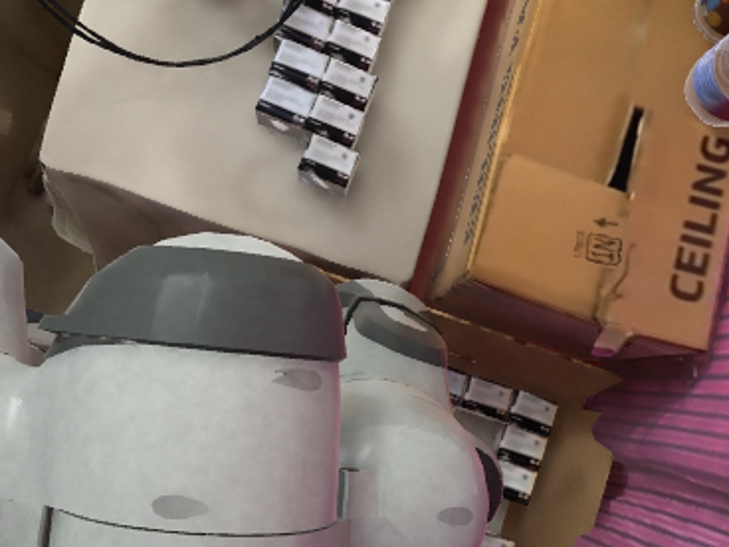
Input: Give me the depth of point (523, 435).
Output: About 43.6 inches
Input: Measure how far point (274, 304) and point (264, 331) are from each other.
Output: About 0.4 inches
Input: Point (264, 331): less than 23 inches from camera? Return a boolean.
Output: True
